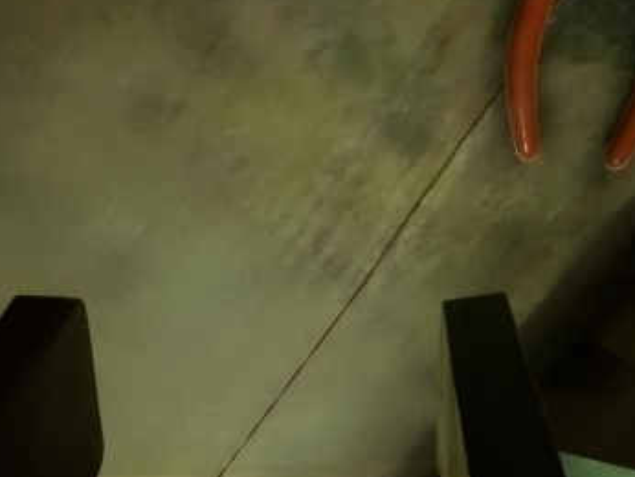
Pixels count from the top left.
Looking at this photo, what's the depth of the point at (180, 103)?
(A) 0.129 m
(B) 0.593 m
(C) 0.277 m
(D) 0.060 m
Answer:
(C)
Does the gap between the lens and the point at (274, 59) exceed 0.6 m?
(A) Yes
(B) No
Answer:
(B)
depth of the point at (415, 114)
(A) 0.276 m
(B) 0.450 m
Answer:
(A)
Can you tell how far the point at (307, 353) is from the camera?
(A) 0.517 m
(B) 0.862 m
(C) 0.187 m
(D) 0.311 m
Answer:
(D)
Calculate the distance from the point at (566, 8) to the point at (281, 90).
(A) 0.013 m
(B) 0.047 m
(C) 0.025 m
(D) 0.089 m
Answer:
(D)
